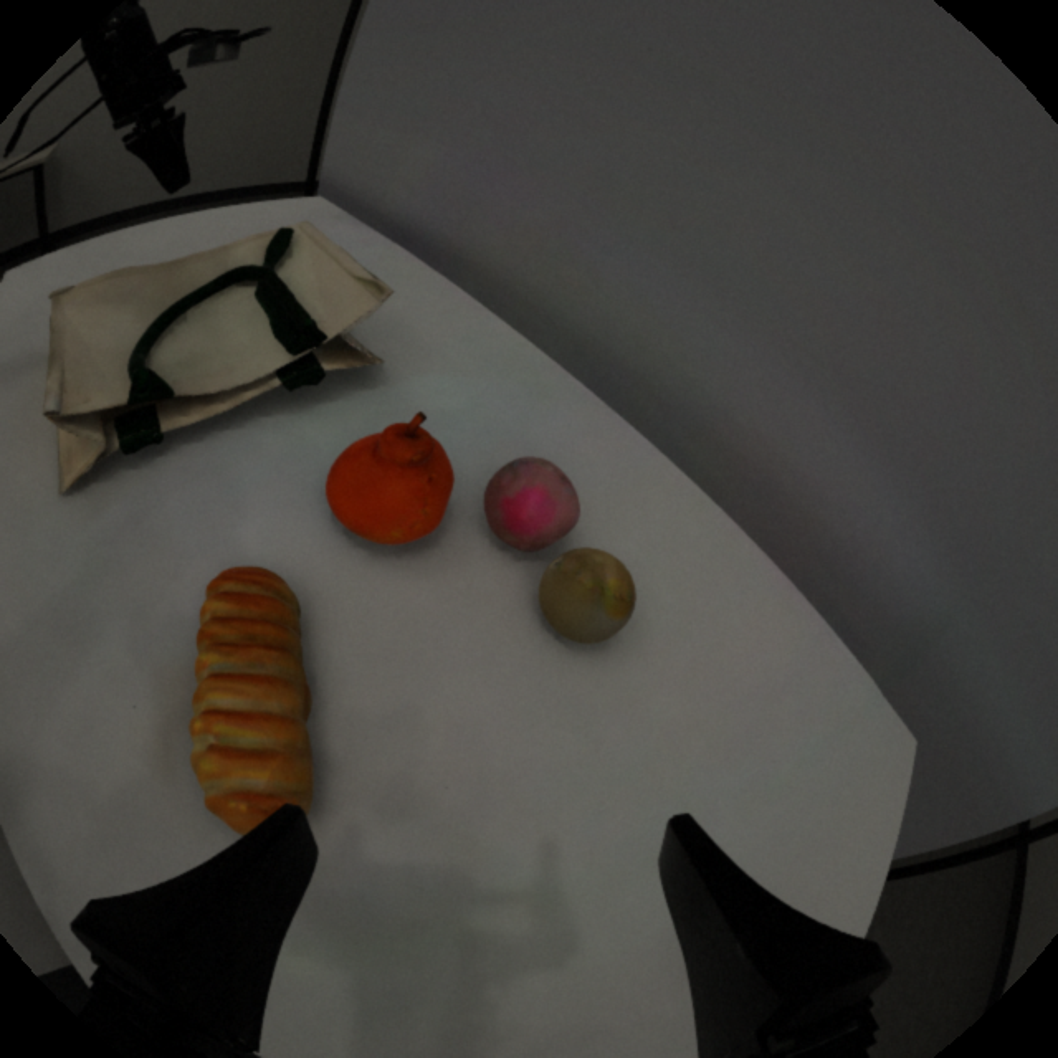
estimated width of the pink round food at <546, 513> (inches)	2.7
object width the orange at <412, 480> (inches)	3.4
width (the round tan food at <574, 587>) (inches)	2.6
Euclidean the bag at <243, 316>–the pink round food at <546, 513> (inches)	13.4
